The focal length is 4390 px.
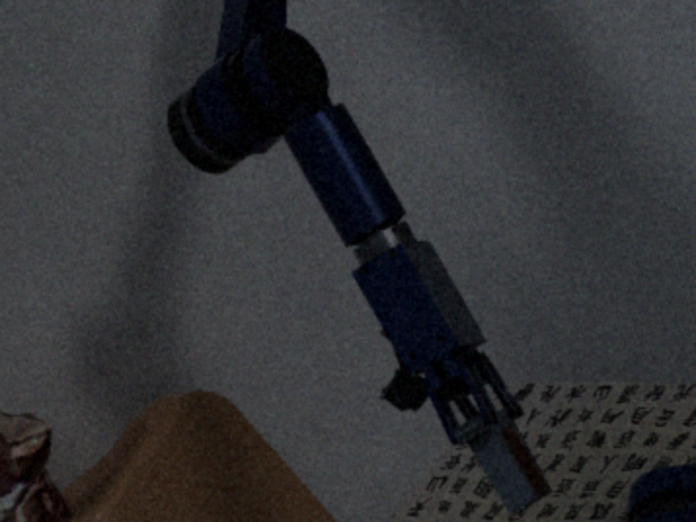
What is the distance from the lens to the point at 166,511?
3250mm

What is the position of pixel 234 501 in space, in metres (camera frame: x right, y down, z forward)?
(-0.085, 0.181, 3.291)

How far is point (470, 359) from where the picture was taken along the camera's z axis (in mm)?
2959

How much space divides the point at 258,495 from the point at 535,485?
375 millimetres

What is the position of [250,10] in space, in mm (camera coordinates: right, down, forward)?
(-68, -174, 3057)

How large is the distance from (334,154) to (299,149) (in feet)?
0.086

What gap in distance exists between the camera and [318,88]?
118.40 inches

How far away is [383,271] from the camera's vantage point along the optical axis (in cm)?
294.9

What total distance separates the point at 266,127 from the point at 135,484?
1.177 feet

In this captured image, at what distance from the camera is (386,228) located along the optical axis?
2971 millimetres

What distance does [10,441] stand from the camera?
2.824 m

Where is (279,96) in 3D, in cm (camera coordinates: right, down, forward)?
(-4.6, -11.2, 297.9)

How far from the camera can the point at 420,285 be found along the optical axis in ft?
9.654

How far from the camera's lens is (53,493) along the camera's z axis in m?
2.843

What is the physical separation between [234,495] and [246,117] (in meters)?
0.402

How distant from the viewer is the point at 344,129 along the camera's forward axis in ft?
9.778
